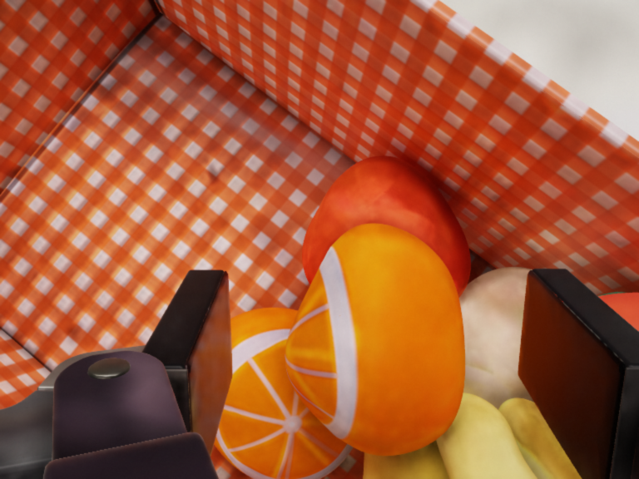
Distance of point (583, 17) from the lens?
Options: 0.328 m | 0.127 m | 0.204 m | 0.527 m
0.328 m
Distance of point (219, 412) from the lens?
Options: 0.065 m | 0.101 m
0.101 m
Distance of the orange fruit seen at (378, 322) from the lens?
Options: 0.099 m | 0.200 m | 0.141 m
0.141 m
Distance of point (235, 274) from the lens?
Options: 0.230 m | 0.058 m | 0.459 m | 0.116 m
0.230 m
